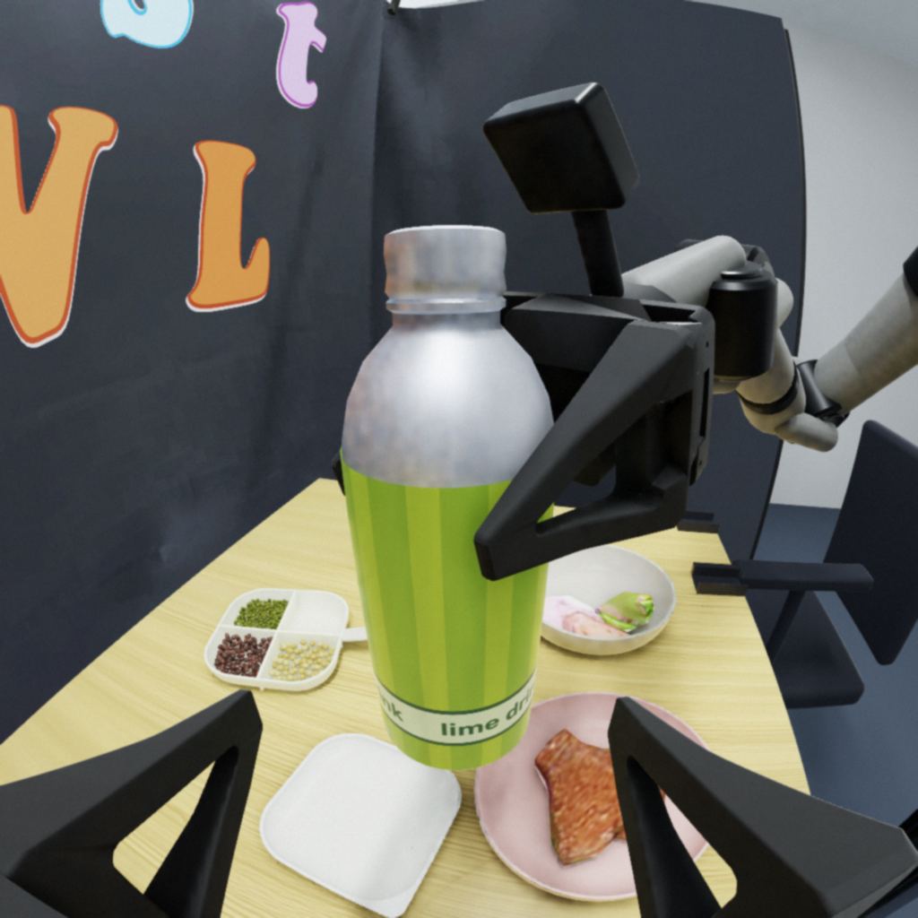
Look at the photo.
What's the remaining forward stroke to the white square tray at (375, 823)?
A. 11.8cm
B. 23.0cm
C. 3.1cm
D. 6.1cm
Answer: A
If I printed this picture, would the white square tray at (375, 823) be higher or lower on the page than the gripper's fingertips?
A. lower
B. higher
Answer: A
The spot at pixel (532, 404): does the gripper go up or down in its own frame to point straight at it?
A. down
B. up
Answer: B
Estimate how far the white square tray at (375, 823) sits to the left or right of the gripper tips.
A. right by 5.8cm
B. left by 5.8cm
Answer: B
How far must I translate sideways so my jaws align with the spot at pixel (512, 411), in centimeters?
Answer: right by 1.9cm
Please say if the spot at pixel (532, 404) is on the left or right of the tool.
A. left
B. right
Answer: B
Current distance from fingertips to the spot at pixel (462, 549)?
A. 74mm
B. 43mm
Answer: B
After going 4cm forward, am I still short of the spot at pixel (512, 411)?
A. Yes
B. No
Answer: B
